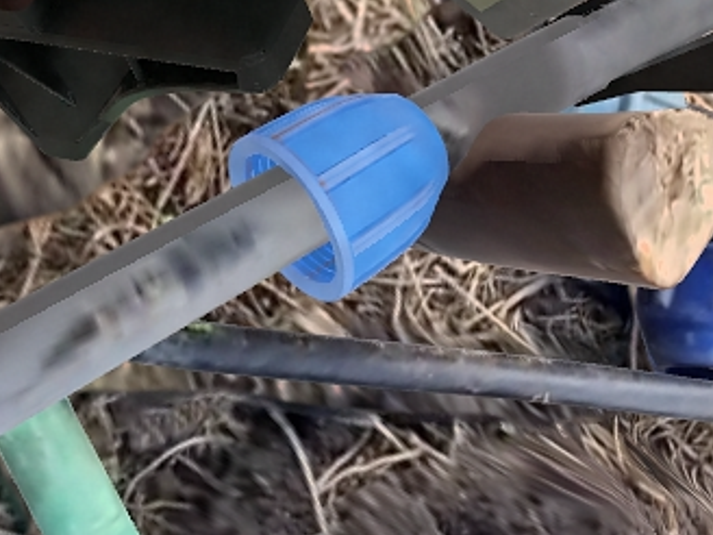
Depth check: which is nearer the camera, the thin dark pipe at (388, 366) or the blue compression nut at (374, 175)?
The blue compression nut

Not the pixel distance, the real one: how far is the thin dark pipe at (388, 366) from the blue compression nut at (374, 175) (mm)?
142 mm

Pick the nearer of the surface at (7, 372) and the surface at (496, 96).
The surface at (7, 372)

